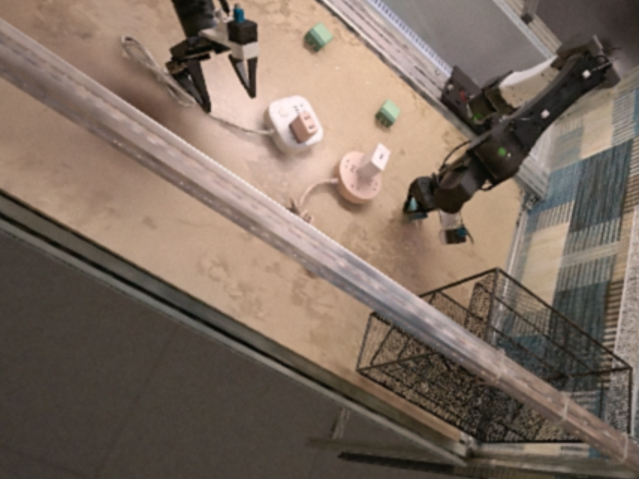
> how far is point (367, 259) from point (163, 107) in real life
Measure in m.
approximately 0.455 m
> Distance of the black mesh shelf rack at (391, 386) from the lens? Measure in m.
approximately 0.836 m
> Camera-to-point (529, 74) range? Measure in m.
approximately 1.067 m
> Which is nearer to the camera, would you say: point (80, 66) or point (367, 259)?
point (80, 66)
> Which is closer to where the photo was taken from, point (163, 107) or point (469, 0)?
point (163, 107)
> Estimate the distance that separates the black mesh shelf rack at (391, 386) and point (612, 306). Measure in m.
approximately 0.516 m
